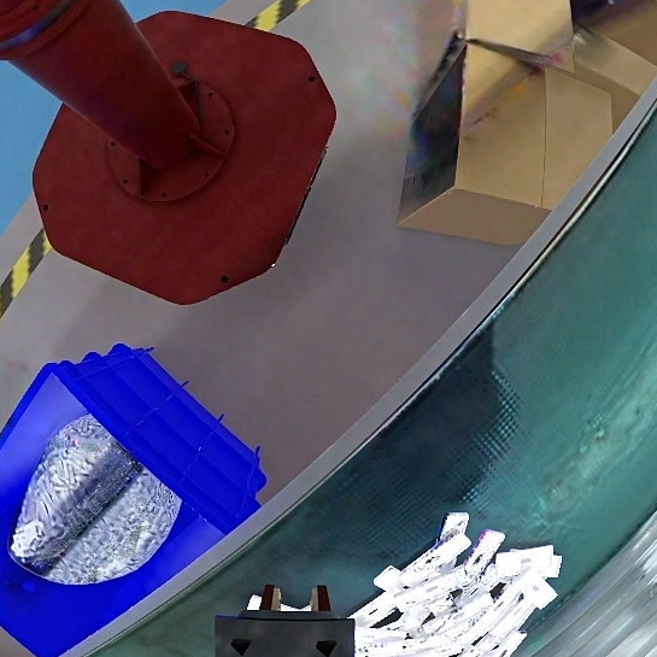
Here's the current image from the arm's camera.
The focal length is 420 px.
the depth at the white cover seen at (510,590) (centimeters)? about 17.4 cm
distance from camera to the clear tray seen at (647,569) (centimeters)? about 16.0 cm
Distance from camera to the spot at pixel (450,162): does it exceed 30 cm? yes
For this image, determine the depth of the spot at pixel (170,439). (in centimeters) about 70.7 cm
